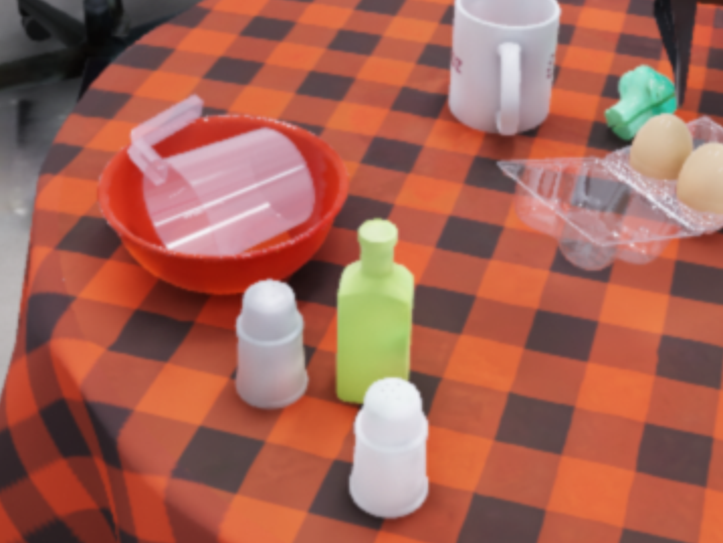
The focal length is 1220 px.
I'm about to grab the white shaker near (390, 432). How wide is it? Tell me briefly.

Something like 3.6 cm.

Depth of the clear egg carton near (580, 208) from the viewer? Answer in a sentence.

The camera is 88.5 cm from the clear egg carton near (580, 208).

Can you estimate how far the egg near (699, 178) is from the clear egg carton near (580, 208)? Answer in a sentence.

My estimate is 9.1 cm.

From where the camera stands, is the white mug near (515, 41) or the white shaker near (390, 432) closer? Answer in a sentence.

The closer one is the white shaker.

